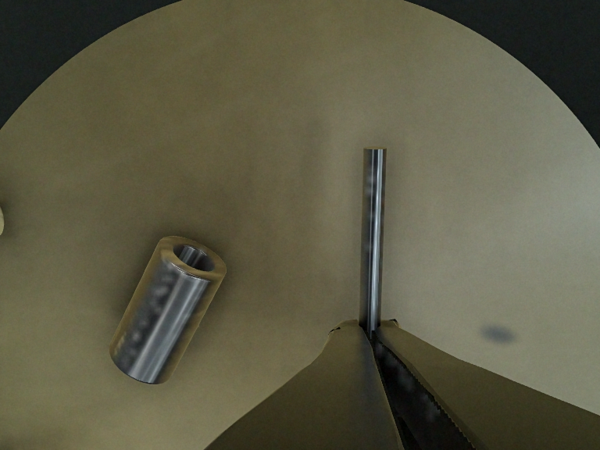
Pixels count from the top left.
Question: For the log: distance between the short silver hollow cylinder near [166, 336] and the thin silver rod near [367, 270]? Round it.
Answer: Between the short silver hollow cylinder near [166, 336] and the thin silver rod near [367, 270], the distance is 4 cm.

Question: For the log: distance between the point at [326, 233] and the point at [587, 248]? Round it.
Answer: Between the point at [326, 233] and the point at [587, 248], the distance is 5 cm.

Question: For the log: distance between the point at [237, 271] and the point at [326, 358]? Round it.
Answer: Between the point at [237, 271] and the point at [326, 358], the distance is 4 cm.

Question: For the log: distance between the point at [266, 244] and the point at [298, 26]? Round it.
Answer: Between the point at [266, 244] and the point at [298, 26], the distance is 4 cm.

